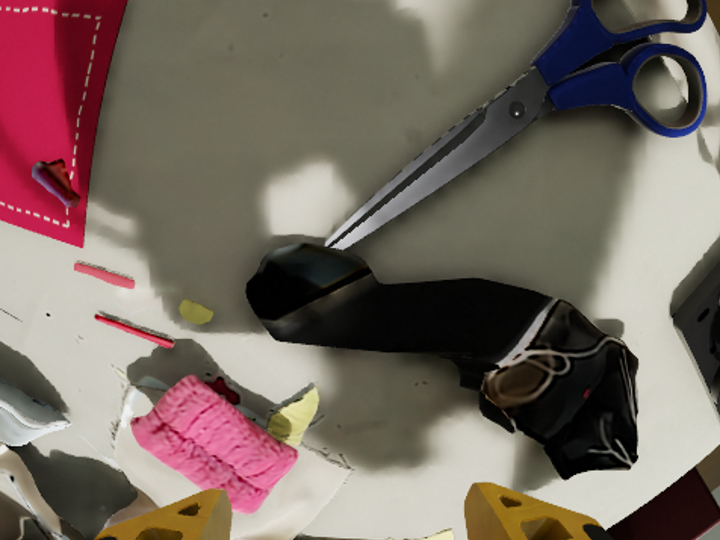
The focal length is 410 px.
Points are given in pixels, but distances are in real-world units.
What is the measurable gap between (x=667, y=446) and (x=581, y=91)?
0.298 metres

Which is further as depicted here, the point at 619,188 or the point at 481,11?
the point at 619,188

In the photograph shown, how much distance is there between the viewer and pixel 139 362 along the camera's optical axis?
7.31 inches

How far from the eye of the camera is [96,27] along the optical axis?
0.377 feet

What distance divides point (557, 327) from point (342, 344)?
0.101m

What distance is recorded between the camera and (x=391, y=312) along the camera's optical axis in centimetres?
17.3

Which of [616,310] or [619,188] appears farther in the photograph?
[616,310]

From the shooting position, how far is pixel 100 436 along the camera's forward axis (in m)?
0.212

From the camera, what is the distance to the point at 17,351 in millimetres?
180

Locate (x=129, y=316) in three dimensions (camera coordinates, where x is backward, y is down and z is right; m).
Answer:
(-0.173, 0.021, -0.109)

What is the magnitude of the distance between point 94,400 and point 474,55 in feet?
0.843

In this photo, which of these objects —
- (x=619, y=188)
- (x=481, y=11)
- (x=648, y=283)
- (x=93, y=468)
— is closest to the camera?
(x=481, y=11)

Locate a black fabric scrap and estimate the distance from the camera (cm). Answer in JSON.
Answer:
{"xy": [531, 387], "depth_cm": 16.9}

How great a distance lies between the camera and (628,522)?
860 millimetres

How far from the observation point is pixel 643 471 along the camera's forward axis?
0.874ft

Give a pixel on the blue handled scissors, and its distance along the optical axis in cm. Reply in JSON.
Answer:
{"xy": [501, 112], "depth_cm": 13.7}

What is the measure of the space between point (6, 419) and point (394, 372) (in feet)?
0.735

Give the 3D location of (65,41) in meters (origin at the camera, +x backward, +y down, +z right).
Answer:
(-0.115, -0.092, -0.111)

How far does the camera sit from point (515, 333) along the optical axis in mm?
179
